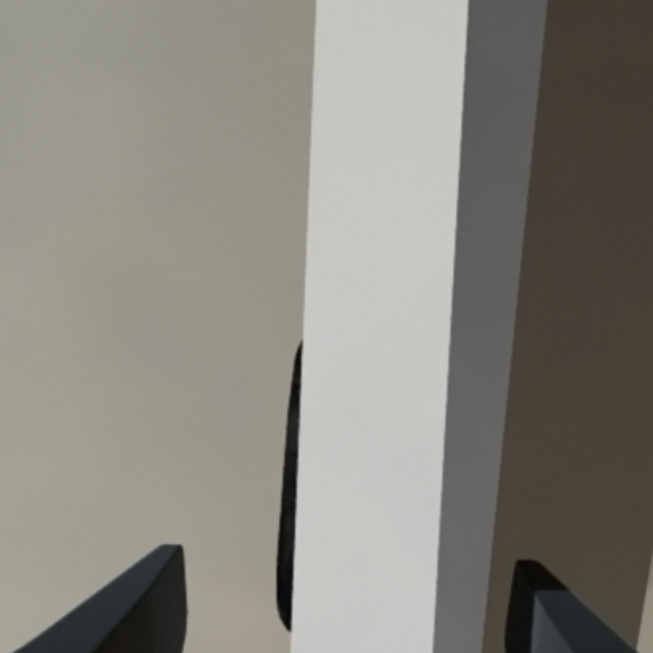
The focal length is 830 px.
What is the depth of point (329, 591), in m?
0.096
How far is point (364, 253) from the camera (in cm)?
9.2
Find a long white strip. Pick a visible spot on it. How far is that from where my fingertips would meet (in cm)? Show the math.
Where the fingertips would meet: pixel (348, 588), depth ≈ 11.2 cm
Long white strip: pixel (399, 5), depth ≈ 9.0 cm
Ahead = object depth - fingertip depth = 9.0 - 11.2 = -2.2 cm
Right of the fingertips ≈ 0.6 cm
Down from the fingertips ≈ -7.0 cm
Total distance = √(ahead² + right² + down²) = √((-2.2)² + 0.6² + (-7.0)²) = 7.4 cm
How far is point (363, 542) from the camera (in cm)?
9.5
